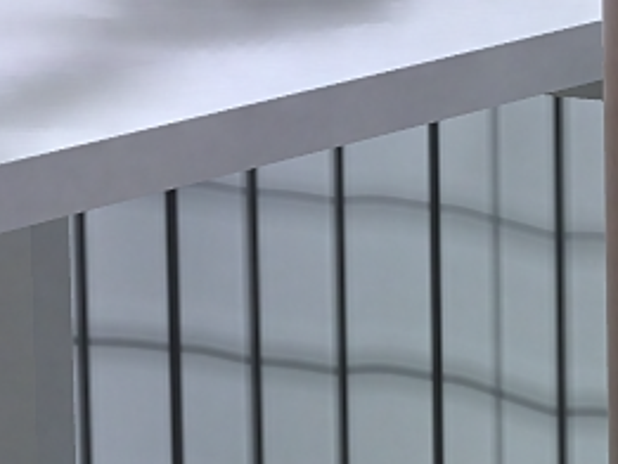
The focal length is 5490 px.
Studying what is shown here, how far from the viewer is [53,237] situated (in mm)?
2710

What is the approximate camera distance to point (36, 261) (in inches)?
106.37

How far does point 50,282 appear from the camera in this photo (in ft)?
8.90

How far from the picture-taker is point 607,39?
200.9 centimetres

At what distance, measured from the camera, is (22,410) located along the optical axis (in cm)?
271.8
